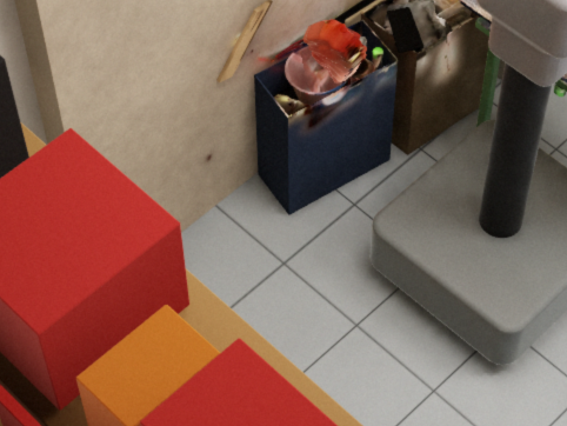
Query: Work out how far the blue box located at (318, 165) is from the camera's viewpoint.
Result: Roughly 4.63 metres.
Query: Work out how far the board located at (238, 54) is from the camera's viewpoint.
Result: Roughly 4.28 metres.
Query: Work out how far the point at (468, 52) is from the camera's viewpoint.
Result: Roughly 4.67 metres.
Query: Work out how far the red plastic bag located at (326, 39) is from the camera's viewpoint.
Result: Roughly 4.14 metres.
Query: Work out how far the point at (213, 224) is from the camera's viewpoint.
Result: Roughly 4.74 metres.
